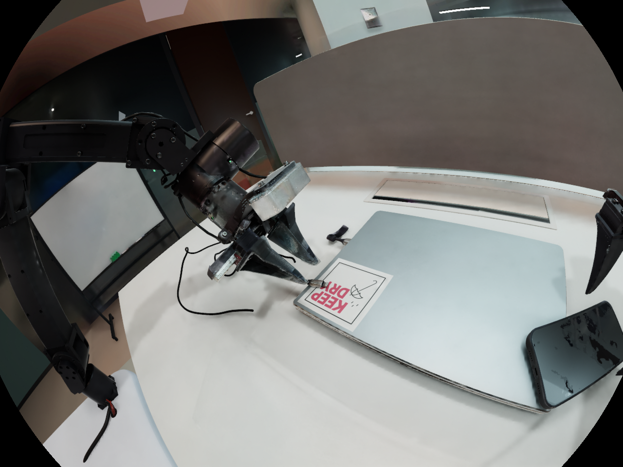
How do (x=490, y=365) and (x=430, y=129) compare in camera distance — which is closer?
(x=490, y=365)

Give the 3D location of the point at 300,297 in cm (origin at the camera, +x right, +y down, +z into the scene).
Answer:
(-1.5, 8.4, 30.1)

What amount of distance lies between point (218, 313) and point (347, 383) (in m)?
0.228

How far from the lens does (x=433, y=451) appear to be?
0.394 ft

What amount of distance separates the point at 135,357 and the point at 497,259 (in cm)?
59.5

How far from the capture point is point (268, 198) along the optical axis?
0.196 meters

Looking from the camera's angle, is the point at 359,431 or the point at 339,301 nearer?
the point at 359,431

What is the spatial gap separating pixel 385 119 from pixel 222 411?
0.611 meters

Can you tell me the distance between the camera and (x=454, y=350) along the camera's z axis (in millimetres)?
175

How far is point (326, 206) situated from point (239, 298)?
27.9 cm

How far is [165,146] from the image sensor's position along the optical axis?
21.5 cm

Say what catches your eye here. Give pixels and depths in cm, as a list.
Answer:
- hatch cover (460, 197): 39.2 cm
- black cable (245, 310): 31.7 cm
- black phone (557, 338): 11.6 cm
- laptop (440, 327): 20.1 cm

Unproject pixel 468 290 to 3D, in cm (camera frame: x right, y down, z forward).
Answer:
(17.7, 6.4, 22.0)

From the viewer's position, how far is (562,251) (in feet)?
0.607

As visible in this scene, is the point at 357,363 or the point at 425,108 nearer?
the point at 357,363

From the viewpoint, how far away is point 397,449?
5.28 inches

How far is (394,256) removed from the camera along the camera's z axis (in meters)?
0.305

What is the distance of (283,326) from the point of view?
29.6cm
